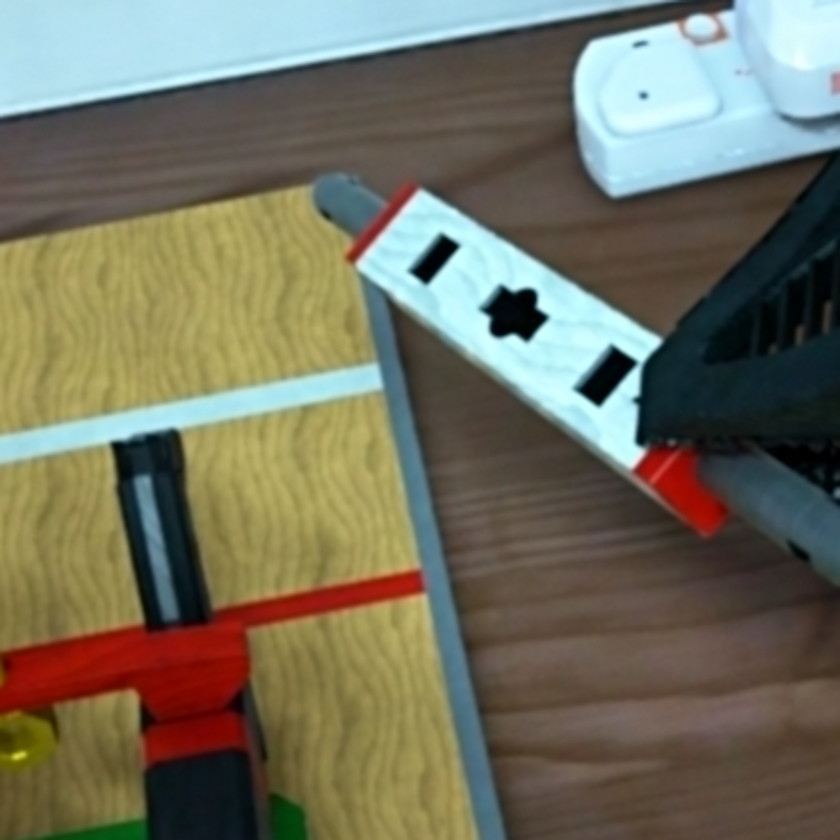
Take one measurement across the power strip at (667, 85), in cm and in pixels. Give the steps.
Real span ≈ 4.0 cm
Edge pixels: (595, 101), (709, 76)
Apparent span = sqrt((709 - 595)^2 + (101 - 76)^2) = 117 px
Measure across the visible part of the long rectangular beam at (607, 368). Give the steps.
Real span ≈ 2.2 cm
Edge pixels: (562, 428), (639, 326)
Apparent span = sqrt((639 - 562)^2 + (428 - 326)^2) = 128 px
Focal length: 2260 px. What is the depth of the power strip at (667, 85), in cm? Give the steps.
Depth = focal length * real span / apparent span = 2260 * 4.0 / 117 = 77.3 cm
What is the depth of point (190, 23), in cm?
83.2
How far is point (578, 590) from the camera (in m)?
0.647
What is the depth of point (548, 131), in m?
0.805
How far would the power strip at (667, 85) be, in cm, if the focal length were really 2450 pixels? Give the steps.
Depth = focal length * real span / apparent span = 2450 * 4.0 / 117 = 83.8 cm
